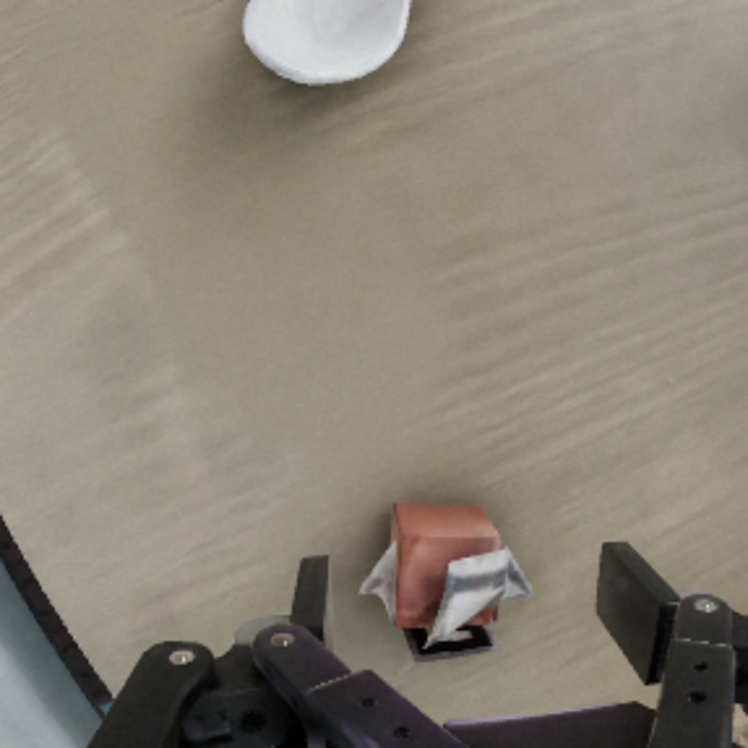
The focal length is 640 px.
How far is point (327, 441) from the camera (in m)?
0.190
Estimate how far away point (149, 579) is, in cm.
19.2
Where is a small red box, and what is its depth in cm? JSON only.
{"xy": [462, 577], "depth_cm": 16.5}
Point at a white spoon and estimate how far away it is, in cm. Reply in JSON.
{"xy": [332, 32], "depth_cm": 15.9}
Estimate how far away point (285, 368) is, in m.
0.184
